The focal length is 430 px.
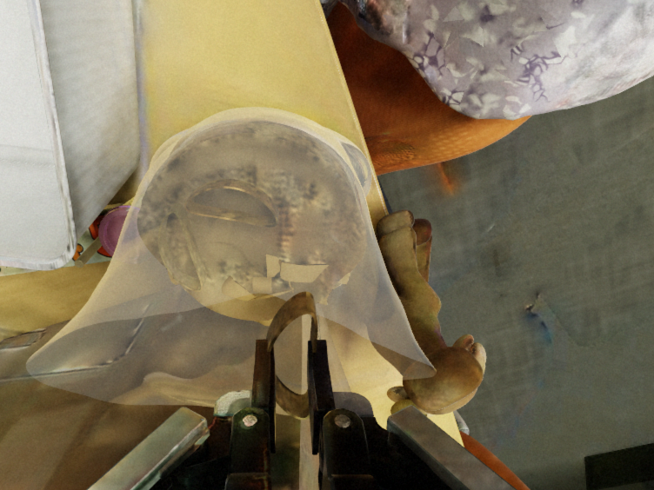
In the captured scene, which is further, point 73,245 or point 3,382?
point 3,382

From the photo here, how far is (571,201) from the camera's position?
1243 millimetres

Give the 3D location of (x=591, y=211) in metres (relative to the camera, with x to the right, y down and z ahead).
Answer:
(0.685, -0.070, 1.259)

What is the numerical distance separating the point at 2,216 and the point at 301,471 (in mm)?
253

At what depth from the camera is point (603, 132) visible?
1175 mm

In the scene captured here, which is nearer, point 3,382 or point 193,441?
point 193,441

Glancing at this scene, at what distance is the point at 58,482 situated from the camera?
217 mm

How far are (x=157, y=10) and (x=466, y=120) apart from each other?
0.835ft

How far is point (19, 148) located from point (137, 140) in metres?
0.106

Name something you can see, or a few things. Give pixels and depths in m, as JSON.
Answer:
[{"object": "brown band", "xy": [308, 306], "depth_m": 0.150}]

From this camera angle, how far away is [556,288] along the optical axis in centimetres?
135.4

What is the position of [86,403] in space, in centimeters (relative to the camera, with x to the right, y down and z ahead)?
(-17.3, 11.5, 28.0)

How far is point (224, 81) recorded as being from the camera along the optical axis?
35.0 cm

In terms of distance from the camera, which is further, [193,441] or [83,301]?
[83,301]

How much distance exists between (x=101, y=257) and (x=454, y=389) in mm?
324

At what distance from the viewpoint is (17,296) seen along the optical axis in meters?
0.412

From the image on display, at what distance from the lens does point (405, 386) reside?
274mm

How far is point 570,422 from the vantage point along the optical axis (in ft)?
5.238
